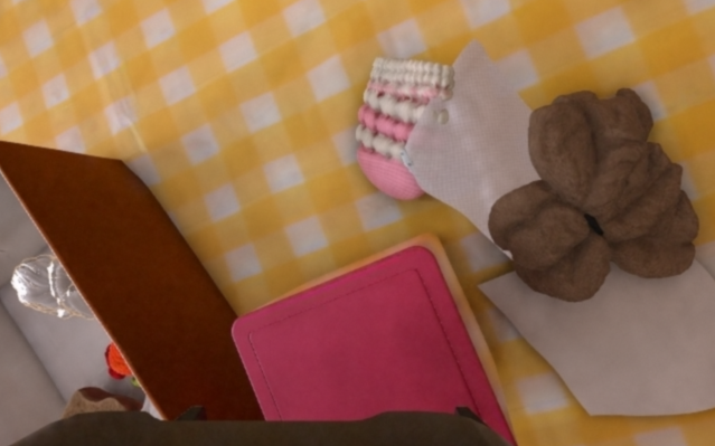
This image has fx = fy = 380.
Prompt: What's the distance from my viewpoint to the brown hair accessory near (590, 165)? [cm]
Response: 22.0 centimeters

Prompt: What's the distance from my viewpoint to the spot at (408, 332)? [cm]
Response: 18.3 centimeters

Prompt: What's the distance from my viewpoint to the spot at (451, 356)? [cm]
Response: 17.9 centimeters

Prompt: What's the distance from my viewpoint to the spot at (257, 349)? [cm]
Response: 20.1 centimeters

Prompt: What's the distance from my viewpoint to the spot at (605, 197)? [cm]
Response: 21.6 centimeters

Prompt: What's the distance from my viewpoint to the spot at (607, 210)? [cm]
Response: 21.9 centimeters

